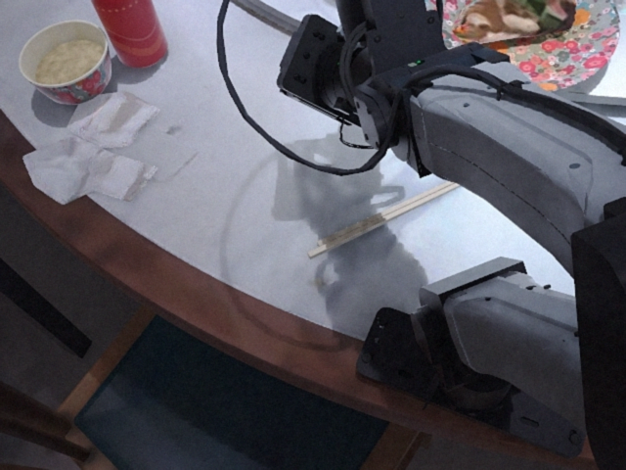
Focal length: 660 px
Is the floral bowl seen at (74, 64) farther from the camera than the beige chopstick seen at (389, 216), or is it the other way around?
Answer: The floral bowl
Is the red drink can seen at (141, 50) farther from the camera than pixel (492, 319), or is it the other way around?
Answer: The red drink can seen at (141, 50)
Is pixel (378, 31) farther from the camera than pixel (499, 48), or is it the other way around?
Answer: Pixel (499, 48)
Is the crumpled tissues seen at (59, 165) farther from the camera than pixel (407, 106), or is it the other way around?
Answer: The crumpled tissues seen at (59, 165)
